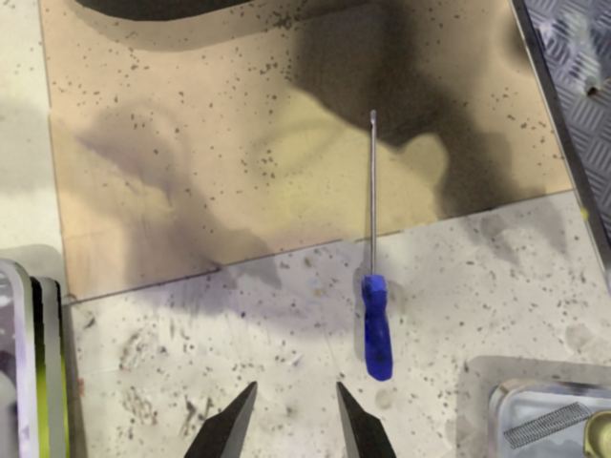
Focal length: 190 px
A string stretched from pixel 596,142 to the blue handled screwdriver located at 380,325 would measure 34.3 centimeters.
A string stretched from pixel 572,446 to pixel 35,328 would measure 56.0 centimeters.
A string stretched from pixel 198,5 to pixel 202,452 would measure 32.2 centimeters.
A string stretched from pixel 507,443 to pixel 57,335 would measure 49.3 centimeters.
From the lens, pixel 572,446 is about 19.6 centimeters away.
